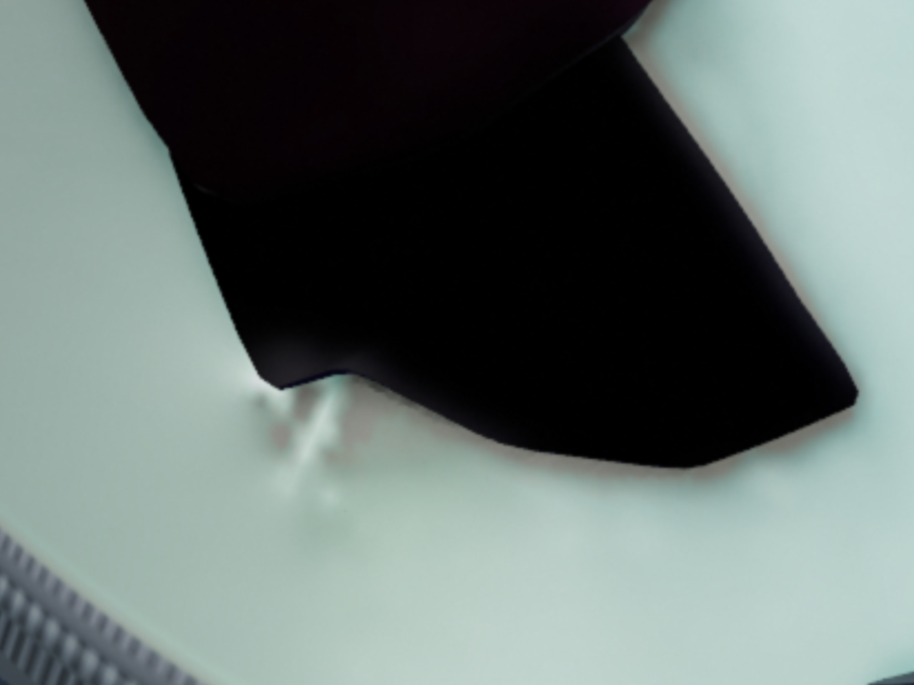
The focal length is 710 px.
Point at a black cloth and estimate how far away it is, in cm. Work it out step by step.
Position in the image: (433, 295)
Edge pixels: (248, 357), (753, 225)
Apparent span = sqrt((753 - 248)^2 + (357 - 225)^2) = 522 px
Actual span ≈ 10.7 cm
Distance from the camera = focal length * actual span / apparent span = 710 * 10.7 / 522 = 14.6 cm
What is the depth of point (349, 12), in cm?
14.6
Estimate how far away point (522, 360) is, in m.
0.133
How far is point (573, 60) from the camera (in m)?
0.151
